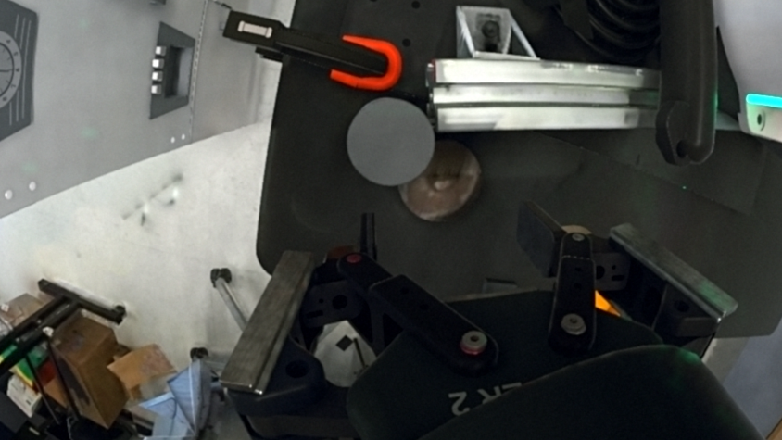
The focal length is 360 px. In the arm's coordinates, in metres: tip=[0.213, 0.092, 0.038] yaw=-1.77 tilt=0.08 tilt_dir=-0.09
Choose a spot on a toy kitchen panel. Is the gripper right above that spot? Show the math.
Toy kitchen panel: pixel (29, 27)
Where the gripper would land: (426, 182)
Gap right in the picture: about -0.315 m
Gap up in the picture: about 0.159 m
Picture right, in the arm's axes = (cos(yaw), sin(yaw)) = (cos(-1.77), sin(-1.77)) = (-0.198, -0.980)
Picture up, in the arm's axes = (-sin(yaw), cos(yaw)) = (0.980, -0.198)
Move = gap right * picture right + gap up * picture up = -0.315 * (-0.198, -0.980) + 0.159 * (0.980, -0.198) = (0.218, 0.277) m
Target = tip + move = (0.213, 0.092) + (0.218, 0.277) = (0.431, 0.369) m
Length of the move = sqrt(0.218^2 + 0.277^2) = 0.352 m
Lined up (within 0.02 m)? 0.352 >= 0.02, so no
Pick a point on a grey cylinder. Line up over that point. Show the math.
Grey cylinder: pixel (400, 139)
Where the gripper would land: (426, 182)
Gap right in the picture: about -0.019 m
Gap up in the picture: about 0.038 m
Picture right, in the arm's axes = (cos(yaw), sin(yaw)) = (cos(-1.77), sin(-1.77)) = (-0.198, -0.980)
Picture up, in the arm's axes = (-sin(yaw), cos(yaw)) = (0.980, -0.198)
Move = gap right * picture right + gap up * picture up = -0.019 * (-0.198, -0.980) + 0.038 * (0.980, -0.198) = (0.041, 0.011) m
Target = tip + move = (0.213, 0.092) + (0.041, 0.011) = (0.254, 0.103) m
Length of the move = sqrt(0.041^2 + 0.011^2) = 0.042 m
Lined up already (within 0.02 m)? 0.042 >= 0.02, so no
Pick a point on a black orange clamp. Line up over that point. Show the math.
Black orange clamp: pixel (363, 56)
Where the gripper would land: (426, 182)
Gap right in the picture: about -0.035 m
Gap up in the picture: about 0.083 m
Picture right, in the arm's axes = (cos(yaw), sin(yaw)) = (cos(-1.77), sin(-1.77)) = (-0.198, -0.980)
Picture up, in the arm's axes = (-sin(yaw), cos(yaw)) = (0.980, -0.198)
Move = gap right * picture right + gap up * picture up = -0.035 * (-0.198, -0.980) + 0.083 * (0.980, -0.198) = (0.088, 0.018) m
Target = tip + move = (0.213, 0.092) + (0.088, 0.018) = (0.301, 0.110) m
Length of the move = sqrt(0.088^2 + 0.018^2) = 0.090 m
Lined up already (within 0.02 m)? 0.090 >= 0.02, so no
